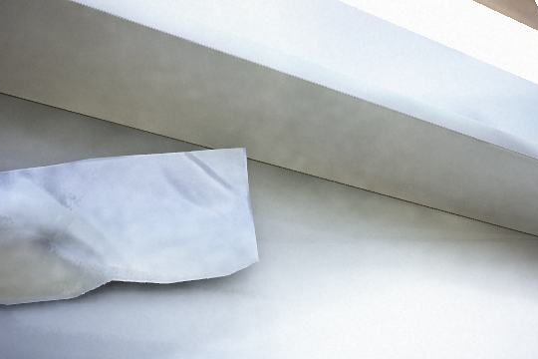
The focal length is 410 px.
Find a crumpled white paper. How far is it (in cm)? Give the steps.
Position in the image: (31, 256)
Opposite edges: (89, 158), (97, 286)
Apparent size = sqrt((97 - 89)^2 + (286 - 158)^2) = 128 px
Real size ≈ 7.9 cm
Depth = focal length * real size / apparent size = 410 * 7.9 / 128 = 25.3 cm
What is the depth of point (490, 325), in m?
0.367
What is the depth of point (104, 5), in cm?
23.7
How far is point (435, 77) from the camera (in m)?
0.332
